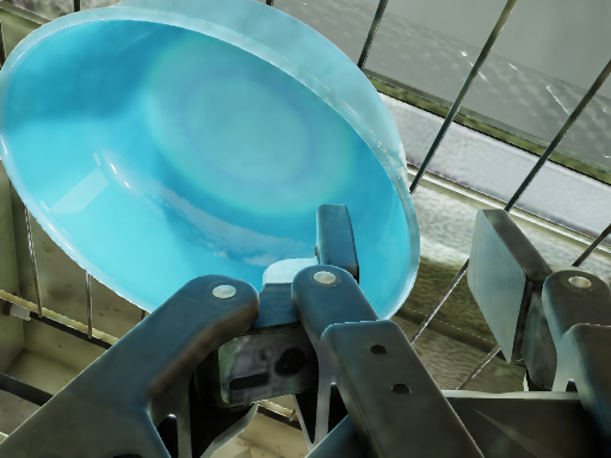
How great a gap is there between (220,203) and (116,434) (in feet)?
0.482

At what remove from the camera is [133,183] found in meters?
0.223

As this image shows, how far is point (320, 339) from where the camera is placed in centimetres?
10.6

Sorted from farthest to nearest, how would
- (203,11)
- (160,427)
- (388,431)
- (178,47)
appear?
(178,47) → (203,11) → (160,427) → (388,431)

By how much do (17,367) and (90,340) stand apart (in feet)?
0.273

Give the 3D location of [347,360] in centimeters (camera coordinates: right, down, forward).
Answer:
(0.6, 1.8, 9.3)

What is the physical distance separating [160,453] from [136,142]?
5.88 inches

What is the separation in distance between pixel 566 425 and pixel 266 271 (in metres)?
0.065

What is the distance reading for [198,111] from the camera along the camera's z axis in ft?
0.658

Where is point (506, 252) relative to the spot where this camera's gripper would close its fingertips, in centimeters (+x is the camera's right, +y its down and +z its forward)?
(1.8, 0.2, -2.6)

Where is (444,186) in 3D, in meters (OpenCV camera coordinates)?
(0.059, -0.018, 0.286)

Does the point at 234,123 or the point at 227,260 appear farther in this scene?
the point at 227,260

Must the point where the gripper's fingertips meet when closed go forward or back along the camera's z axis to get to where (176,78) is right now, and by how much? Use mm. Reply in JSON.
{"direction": "forward", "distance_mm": 22}

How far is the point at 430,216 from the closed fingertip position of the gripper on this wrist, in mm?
126

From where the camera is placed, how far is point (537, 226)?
0.933 ft

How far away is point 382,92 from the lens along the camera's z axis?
265 millimetres

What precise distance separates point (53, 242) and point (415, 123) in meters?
0.231

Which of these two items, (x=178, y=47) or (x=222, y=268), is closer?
(x=178, y=47)

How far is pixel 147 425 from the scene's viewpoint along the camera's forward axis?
3.40 inches

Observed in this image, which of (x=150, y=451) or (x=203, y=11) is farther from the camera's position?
(x=203, y=11)

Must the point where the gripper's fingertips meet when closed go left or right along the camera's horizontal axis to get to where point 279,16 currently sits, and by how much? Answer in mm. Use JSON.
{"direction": "left", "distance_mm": 32}

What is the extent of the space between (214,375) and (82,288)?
1.062ft

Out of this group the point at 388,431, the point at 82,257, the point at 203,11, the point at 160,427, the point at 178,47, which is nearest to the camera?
the point at 388,431

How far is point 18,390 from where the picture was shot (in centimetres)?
27.7

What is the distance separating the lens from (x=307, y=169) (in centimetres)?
20.4

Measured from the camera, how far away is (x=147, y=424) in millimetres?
87

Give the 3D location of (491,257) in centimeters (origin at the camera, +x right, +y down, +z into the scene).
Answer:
(4.3, 0.7, 15.6)
